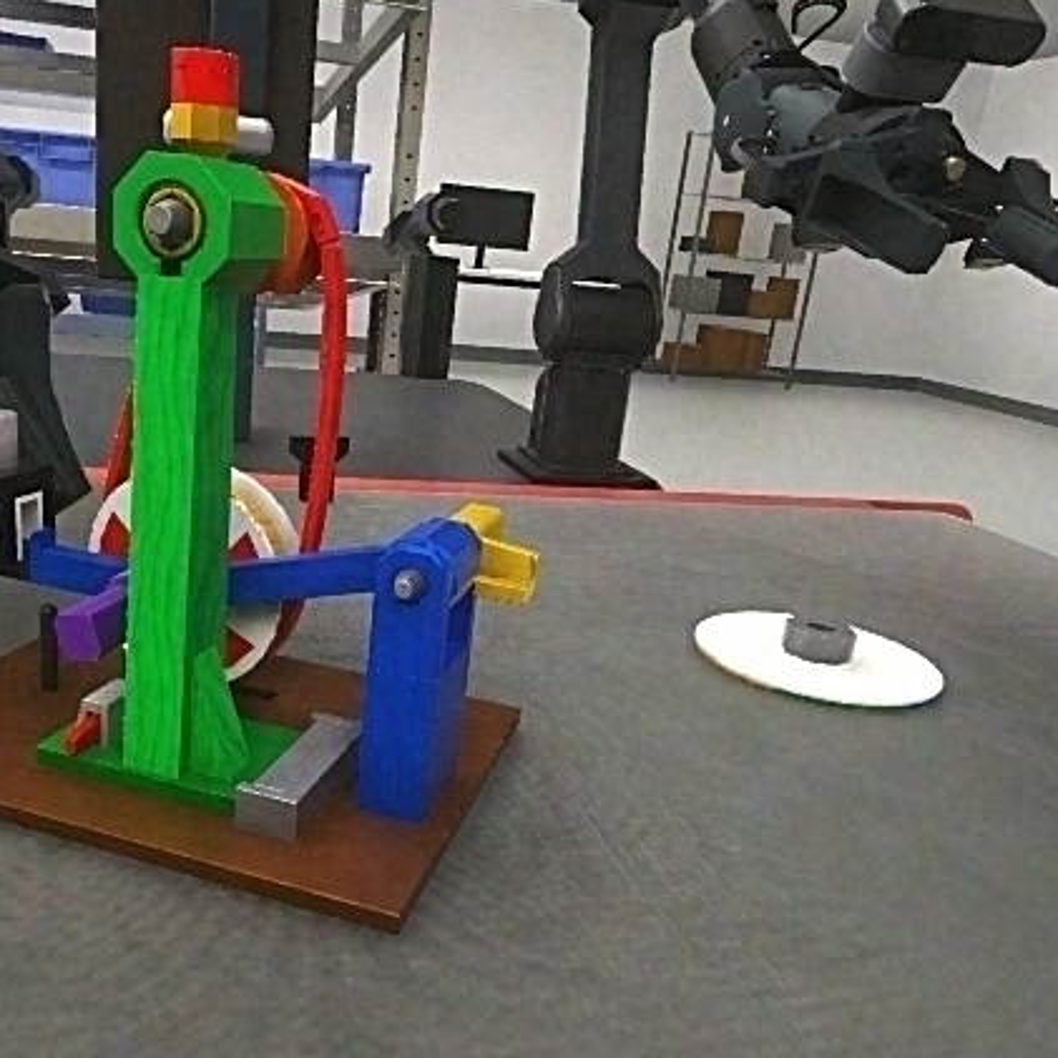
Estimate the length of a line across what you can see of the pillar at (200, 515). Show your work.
True size ≈ 17.0 cm
Endpoints: (161, 796), (249, 166)
Size in pixels = √((249 - 161)² + (796 - 166)²) = 636 px
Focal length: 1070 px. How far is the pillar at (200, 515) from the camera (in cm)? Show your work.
Depth = focal length · true size / size in pixels = 1070 · 17.0 / 636 = 28.6 cm
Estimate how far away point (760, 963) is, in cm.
26.6
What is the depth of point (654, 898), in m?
0.289
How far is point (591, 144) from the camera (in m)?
0.869
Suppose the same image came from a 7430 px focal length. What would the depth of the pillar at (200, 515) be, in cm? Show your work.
Depth = focal length · true size / size in pixels = 7430 · 17.0 / 636 = 198.6 cm
